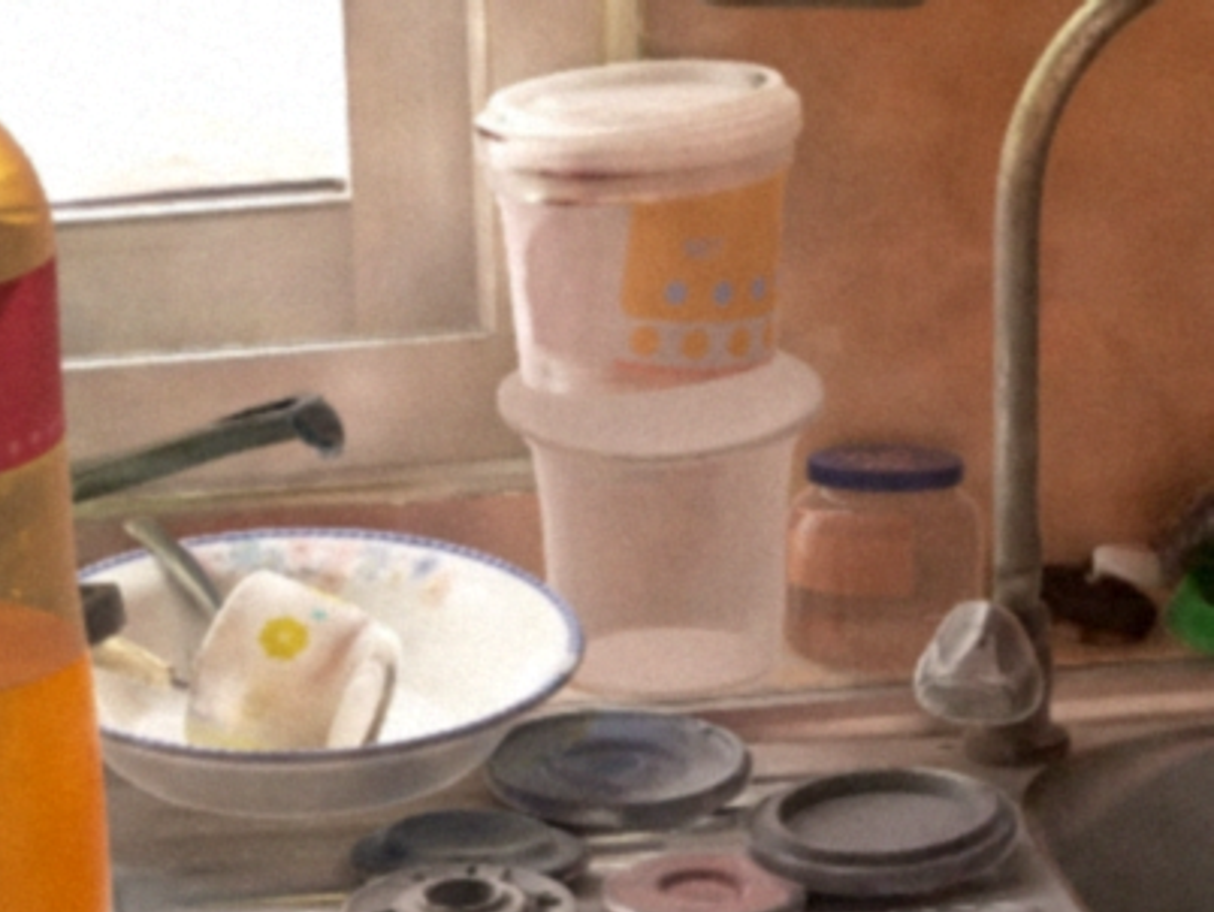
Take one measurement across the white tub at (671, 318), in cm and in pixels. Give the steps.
Actual size: about 10.3 cm
Opposite edges: (513, 298), (779, 276)
Apparent size = sqrt((779 - 513)^2 + (298 - 276)^2) = 267 px
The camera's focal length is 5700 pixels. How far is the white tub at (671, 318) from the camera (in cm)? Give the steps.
Distance from the camera = focal length * actual size / apparent size = 5700 * 10.3 / 267 = 219.9 cm
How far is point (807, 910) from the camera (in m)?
2.056
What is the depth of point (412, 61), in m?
2.339
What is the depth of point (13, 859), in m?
1.864
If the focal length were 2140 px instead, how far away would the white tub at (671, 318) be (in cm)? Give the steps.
Distance from the camera = focal length * actual size / apparent size = 2140 * 10.3 / 267 = 82.6 cm
